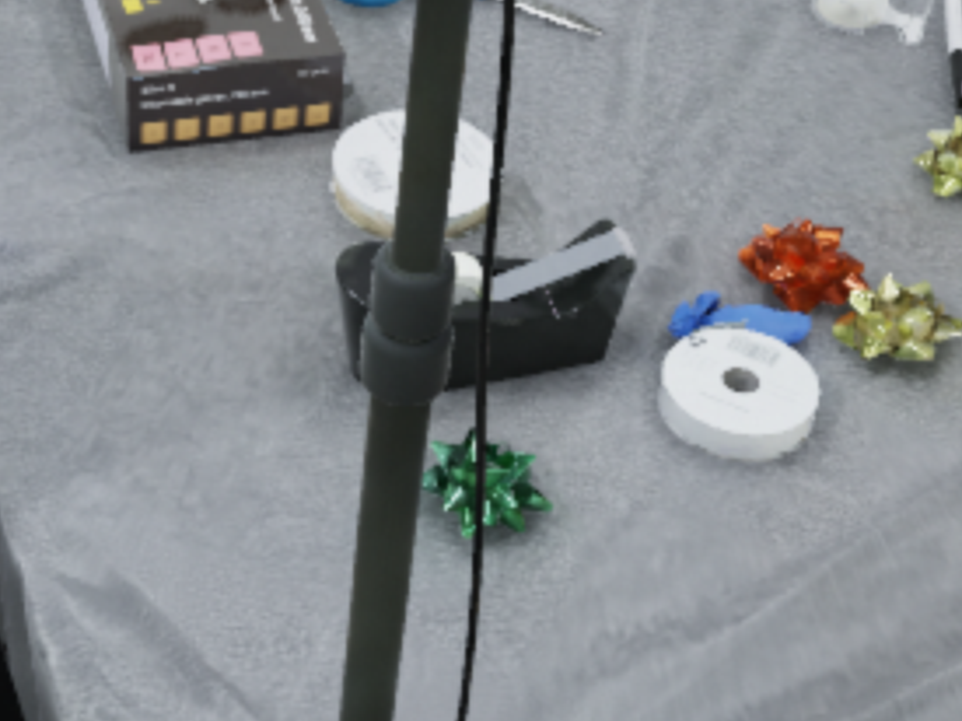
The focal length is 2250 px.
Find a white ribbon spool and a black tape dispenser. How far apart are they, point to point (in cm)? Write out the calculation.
White ribbon spool: pixel (711, 400), depth ~ 116.8 cm
Black tape dispenser: pixel (561, 323), depth ~ 118.0 cm
Offset in the image plane ~ 8.7 cm
Depth offset = 118.0 - 116.8 = 1.2 cm
Straight-line distance = sqrt(offset in the image plane**2 + depth offset**2) = sqrt(8.7**2 + 1.2**2) = 8.8 cm
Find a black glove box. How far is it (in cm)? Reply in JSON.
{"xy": [162, 43], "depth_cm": 132.0}
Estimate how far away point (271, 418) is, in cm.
117.0
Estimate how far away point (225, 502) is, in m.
1.126
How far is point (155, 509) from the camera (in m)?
1.119
